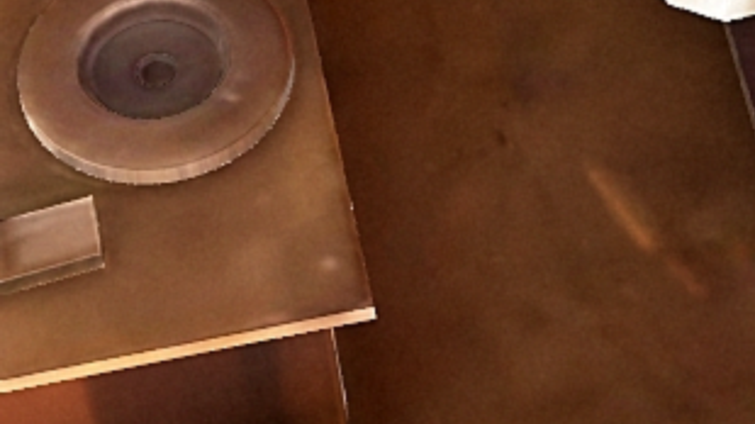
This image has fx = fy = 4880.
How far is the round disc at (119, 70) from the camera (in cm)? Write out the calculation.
Physical size: about 10.1 cm
Endpoints: (17, 70), (294, 70)
Size in pixels = 294 - 17 = 277 px
Distance from the camera = focal length * physical size / size in pixels = 4880 * 10.1 / 277 = 177.9 cm
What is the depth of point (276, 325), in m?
1.711
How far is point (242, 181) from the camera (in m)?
1.750
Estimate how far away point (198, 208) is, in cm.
174.3
